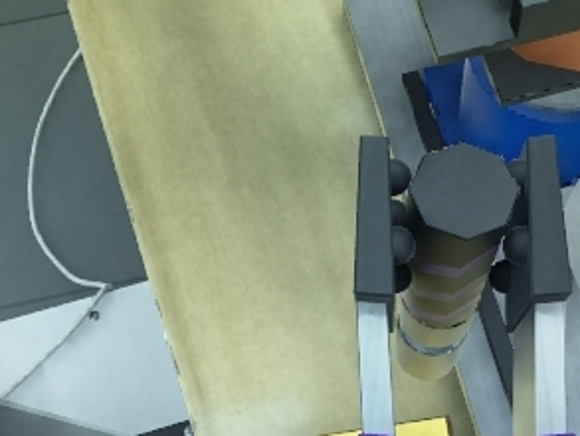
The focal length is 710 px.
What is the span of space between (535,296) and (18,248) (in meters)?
1.127

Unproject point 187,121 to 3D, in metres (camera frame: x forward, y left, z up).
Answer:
(0.276, 0.037, 0.036)

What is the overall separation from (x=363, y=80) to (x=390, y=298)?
0.207 metres

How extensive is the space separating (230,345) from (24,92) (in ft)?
3.587

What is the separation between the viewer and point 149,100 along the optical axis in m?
0.283

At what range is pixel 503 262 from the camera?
0.287 feet

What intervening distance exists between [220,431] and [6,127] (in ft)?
3.550

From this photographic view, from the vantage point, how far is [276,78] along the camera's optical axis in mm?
278

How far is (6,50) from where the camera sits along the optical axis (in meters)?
1.266

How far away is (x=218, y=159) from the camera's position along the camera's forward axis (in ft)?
0.879

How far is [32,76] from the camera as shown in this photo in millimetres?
1238

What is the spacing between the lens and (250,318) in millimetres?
242

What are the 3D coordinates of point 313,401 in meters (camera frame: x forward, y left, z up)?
(0.228, -0.008, -0.059)

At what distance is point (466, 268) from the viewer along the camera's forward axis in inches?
3.16
